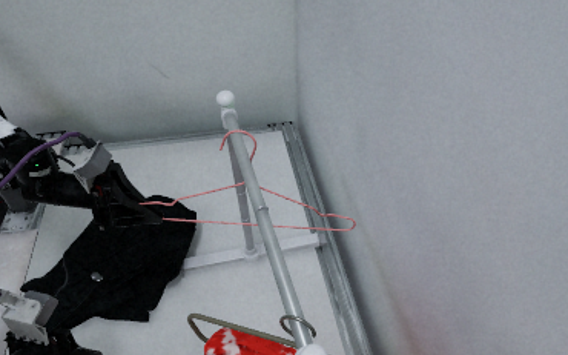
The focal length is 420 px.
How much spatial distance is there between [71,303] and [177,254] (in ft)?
0.783

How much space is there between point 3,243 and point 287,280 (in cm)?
97.3

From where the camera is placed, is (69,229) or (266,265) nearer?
(266,265)

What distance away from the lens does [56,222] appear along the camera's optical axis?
122.7cm

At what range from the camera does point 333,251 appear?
1.138m

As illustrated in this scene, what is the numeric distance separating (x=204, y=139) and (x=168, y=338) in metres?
0.746

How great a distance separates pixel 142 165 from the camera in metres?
1.391

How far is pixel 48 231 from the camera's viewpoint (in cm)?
120.4

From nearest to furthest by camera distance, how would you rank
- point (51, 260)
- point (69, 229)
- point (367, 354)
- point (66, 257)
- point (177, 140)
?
point (367, 354) → point (66, 257) → point (51, 260) → point (69, 229) → point (177, 140)

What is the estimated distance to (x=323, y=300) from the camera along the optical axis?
3.284ft

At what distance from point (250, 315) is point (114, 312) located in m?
0.309

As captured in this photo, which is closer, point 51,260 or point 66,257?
point 66,257

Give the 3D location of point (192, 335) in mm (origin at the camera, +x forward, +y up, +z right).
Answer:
(955, -355, -201)

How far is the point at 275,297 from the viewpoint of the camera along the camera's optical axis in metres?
1.015

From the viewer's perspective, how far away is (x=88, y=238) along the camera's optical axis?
1.083 metres

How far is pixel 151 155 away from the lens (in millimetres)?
1423

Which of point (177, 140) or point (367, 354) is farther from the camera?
point (177, 140)

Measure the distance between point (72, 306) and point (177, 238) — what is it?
0.271 metres

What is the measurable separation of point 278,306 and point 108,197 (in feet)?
1.535

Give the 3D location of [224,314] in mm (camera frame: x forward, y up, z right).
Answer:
(990, -320, -135)

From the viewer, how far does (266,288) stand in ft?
3.398

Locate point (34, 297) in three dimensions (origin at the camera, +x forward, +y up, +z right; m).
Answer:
(0.645, -0.174, -0.353)

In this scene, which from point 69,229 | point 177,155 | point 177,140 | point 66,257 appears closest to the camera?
point 66,257
